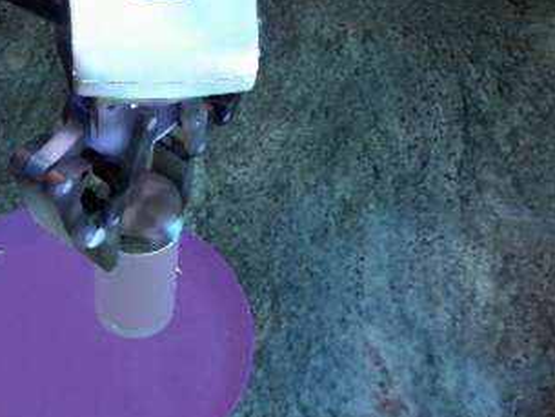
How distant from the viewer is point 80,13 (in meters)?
0.444

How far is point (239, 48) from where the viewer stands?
0.447 meters

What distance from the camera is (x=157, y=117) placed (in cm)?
56.2

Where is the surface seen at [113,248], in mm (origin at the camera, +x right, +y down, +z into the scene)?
(-77, 19, 618)

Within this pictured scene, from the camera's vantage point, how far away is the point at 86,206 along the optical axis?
0.595 m

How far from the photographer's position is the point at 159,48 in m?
0.442

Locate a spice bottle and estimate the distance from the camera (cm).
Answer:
(121, 299), 66.3 cm

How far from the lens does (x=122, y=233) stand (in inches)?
24.46

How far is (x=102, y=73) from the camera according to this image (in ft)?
1.447

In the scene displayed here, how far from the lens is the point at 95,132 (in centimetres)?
54.2
